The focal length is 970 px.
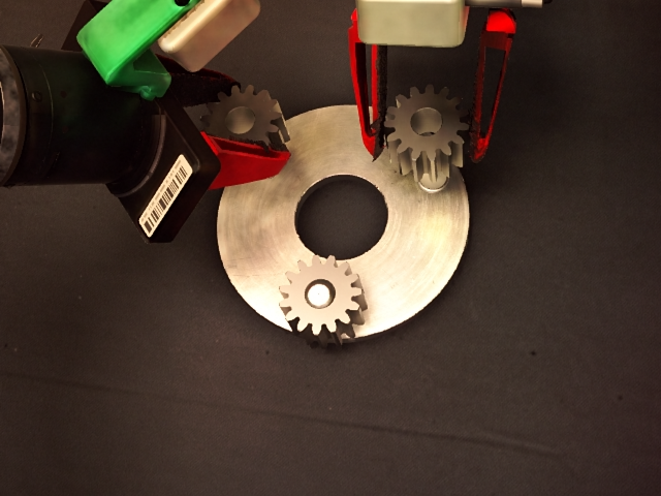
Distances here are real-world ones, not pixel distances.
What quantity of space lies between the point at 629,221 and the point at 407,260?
118 millimetres

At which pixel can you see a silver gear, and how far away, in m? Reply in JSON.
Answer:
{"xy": [423, 116], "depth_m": 0.481}

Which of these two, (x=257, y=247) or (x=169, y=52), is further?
(x=257, y=247)

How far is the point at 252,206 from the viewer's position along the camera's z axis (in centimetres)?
53.4

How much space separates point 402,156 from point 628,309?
0.460ft

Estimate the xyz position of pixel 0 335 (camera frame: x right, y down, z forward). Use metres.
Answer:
(-0.182, 0.048, 0.536)

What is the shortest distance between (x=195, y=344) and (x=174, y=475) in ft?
0.23

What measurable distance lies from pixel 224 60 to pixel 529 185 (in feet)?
0.64

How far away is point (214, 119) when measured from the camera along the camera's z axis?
0.49 m

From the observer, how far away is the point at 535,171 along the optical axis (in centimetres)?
52.8

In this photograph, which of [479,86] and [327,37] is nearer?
[479,86]

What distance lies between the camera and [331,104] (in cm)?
56.1

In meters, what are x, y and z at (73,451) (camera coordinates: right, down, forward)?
(-0.133, 0.105, 0.505)

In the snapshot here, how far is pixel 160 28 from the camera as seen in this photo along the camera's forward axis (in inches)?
15.15

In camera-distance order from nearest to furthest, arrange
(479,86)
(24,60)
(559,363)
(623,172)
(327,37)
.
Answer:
(24,60)
(479,86)
(559,363)
(623,172)
(327,37)

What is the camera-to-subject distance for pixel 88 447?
1.656ft

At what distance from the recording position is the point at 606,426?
473 millimetres

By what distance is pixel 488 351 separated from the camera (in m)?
0.49
